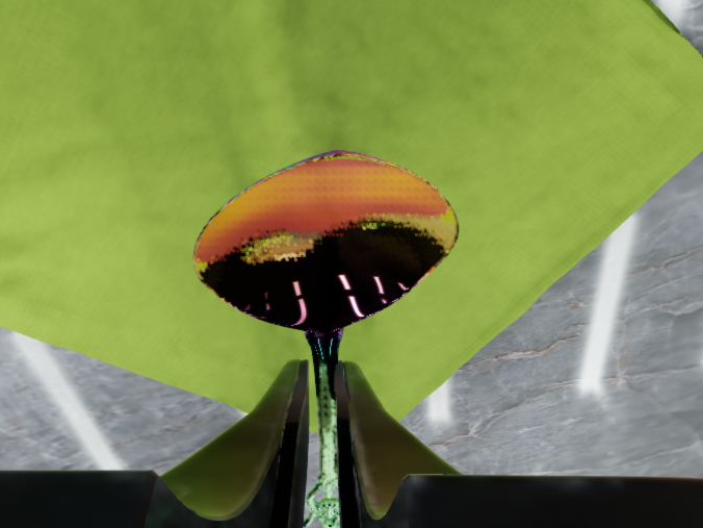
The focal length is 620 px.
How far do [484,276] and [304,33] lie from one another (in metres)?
0.109

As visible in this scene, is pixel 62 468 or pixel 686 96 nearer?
pixel 686 96

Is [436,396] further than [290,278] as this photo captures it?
Yes

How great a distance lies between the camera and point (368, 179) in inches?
3.12

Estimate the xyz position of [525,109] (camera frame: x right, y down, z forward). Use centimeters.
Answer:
(5.2, -4.6, 18.3)

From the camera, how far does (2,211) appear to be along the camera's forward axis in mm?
180

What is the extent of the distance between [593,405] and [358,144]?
18.0 centimetres

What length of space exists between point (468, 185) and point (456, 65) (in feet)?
0.133

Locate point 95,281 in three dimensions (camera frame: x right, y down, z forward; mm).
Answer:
(-85, 6, 205)

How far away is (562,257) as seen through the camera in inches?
8.74

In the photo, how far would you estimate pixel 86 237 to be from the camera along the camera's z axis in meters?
0.192

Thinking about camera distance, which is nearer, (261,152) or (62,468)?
(261,152)

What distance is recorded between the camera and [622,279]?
236mm

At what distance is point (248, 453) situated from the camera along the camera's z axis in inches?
3.47

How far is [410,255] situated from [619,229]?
0.447ft

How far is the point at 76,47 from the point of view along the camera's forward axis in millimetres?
155

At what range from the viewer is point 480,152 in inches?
7.49
